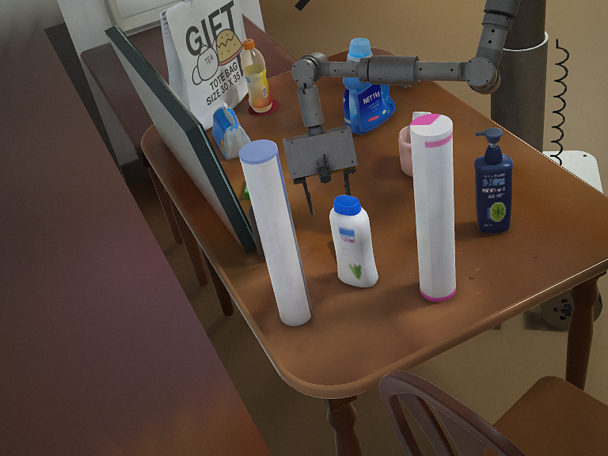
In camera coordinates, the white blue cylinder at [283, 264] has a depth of 4.6 ft.
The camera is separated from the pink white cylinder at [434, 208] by 4.4 ft.
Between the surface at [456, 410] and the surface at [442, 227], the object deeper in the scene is the surface at [442, 227].
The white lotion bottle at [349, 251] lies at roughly 4.9 ft from the camera.
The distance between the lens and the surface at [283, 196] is 4.4 ft.
